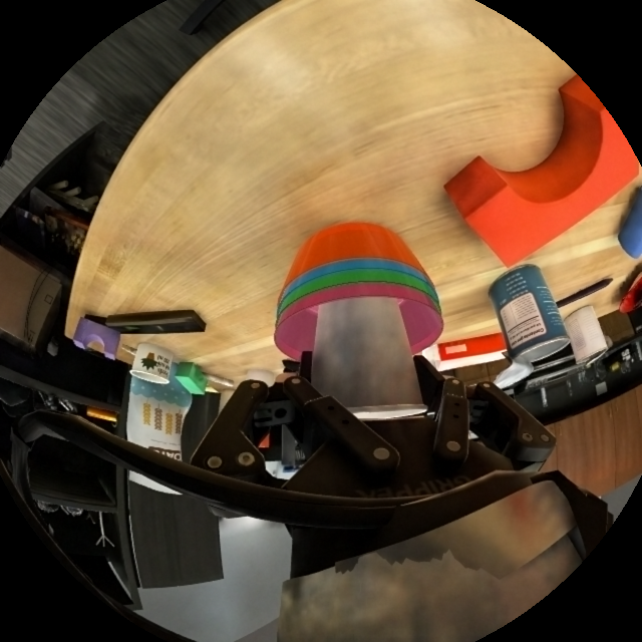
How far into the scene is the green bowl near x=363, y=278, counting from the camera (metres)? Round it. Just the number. 0.12
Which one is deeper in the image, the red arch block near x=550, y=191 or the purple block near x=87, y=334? purple block
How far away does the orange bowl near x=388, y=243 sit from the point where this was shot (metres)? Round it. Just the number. 0.14
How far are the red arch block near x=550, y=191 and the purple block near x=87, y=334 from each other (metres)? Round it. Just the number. 0.53
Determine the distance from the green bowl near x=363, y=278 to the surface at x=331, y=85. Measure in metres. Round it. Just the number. 0.10
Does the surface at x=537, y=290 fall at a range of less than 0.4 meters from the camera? yes
